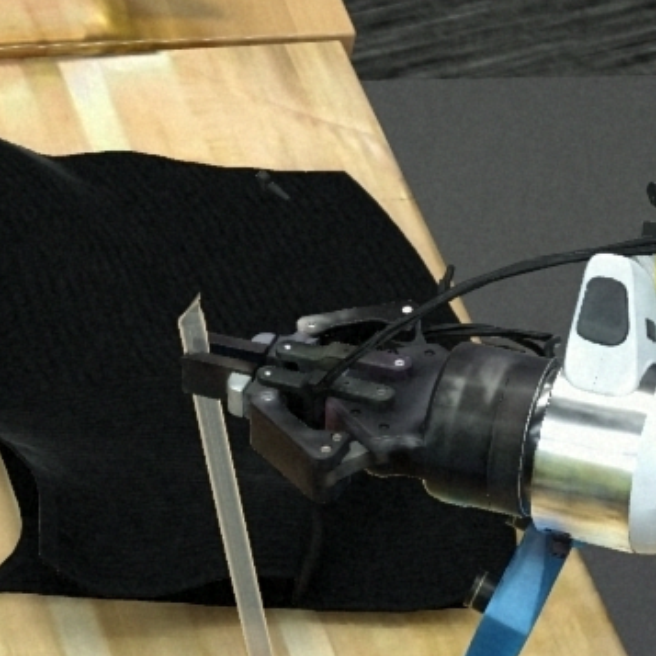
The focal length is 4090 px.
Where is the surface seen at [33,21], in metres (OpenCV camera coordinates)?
(-0.203, -0.212, 2.819)

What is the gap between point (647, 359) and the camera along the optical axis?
6.123 ft

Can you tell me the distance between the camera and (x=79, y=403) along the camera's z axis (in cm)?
251.4

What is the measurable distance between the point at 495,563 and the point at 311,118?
44.6cm

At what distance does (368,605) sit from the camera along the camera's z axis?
7.983 feet

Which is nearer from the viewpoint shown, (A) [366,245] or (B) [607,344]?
(B) [607,344]

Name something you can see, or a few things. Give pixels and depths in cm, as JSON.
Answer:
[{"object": "clear plastic tube", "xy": [215, 438], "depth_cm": 195.4}]

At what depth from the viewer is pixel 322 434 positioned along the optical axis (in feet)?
6.134

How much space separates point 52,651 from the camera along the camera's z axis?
2.378 m

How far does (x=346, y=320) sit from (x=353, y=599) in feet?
1.715

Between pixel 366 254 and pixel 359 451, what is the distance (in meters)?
0.803

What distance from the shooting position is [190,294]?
2609 mm

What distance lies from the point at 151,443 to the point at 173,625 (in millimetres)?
128

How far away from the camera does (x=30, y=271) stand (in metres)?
2.598

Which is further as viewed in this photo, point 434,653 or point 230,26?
point 230,26

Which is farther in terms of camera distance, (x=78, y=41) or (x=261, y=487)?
(x=78, y=41)

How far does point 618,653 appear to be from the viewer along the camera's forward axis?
2.455 meters

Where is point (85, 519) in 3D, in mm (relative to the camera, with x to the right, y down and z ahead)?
(-142, 112, 2391)
